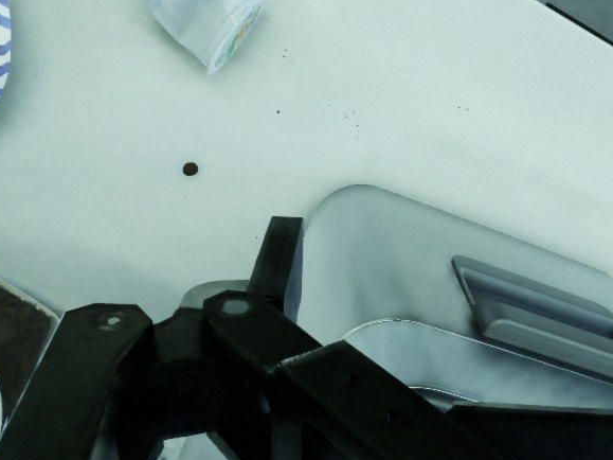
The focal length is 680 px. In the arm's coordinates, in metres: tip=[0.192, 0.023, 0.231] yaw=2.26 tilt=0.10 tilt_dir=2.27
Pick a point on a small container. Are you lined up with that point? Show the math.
Small container: pixel (218, 25)
Where the gripper would land: (370, 45)
Gap right in the picture ≈ -0.083 m
Gap up in the picture ≈ 0.013 m
Picture right, in the arm's axes = (cos(yaw), sin(yaw)) = (cos(2.26), sin(2.26)) = (-0.636, 0.772)
Picture up, in the arm's axes = (-sin(yaw), cos(yaw)) = (-0.772, -0.636)
Move = gap right · picture right + gap up · picture up = -0.083 · (-0.636, 0.772) + 0.013 · (-0.772, -0.636) = (0.043, -0.072) m
Goal = tip + move = (0.192, 0.023) + (0.043, -0.072) = (0.235, -0.049) m
Length of the move = √(0.043² + (-0.072)²) = 0.084 m
Lined up (within 0.02 m)? 0.084 ≥ 0.02, so no
